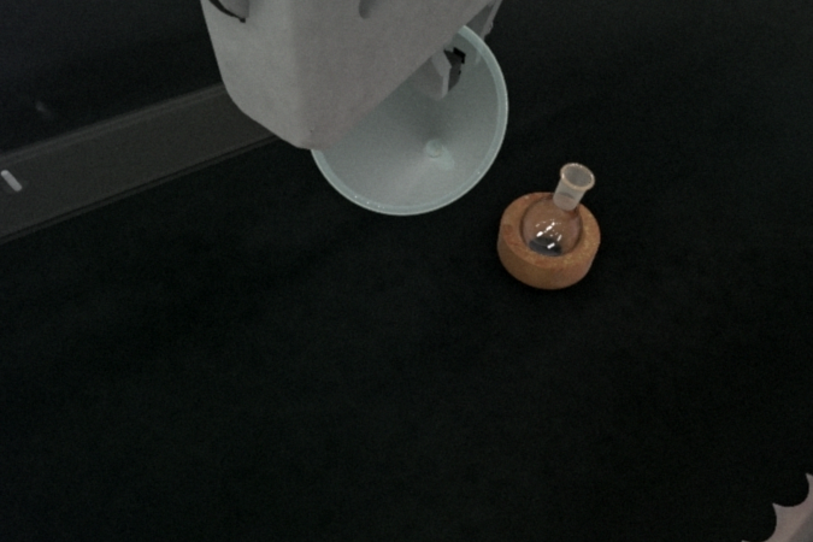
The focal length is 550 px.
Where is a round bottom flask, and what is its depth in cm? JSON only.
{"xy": [551, 213], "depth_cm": 41.2}
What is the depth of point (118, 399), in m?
0.374
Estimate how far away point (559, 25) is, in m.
0.664
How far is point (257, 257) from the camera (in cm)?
44.7
